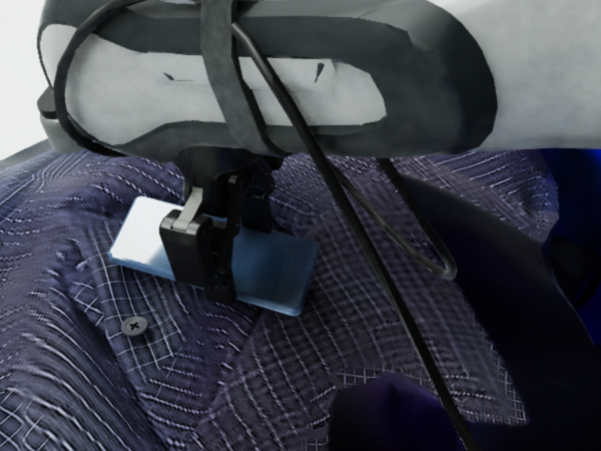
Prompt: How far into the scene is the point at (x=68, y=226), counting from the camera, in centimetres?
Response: 88.3

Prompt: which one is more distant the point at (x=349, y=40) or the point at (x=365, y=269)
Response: point at (x=365, y=269)

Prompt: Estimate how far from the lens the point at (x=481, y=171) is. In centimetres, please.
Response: 108.8

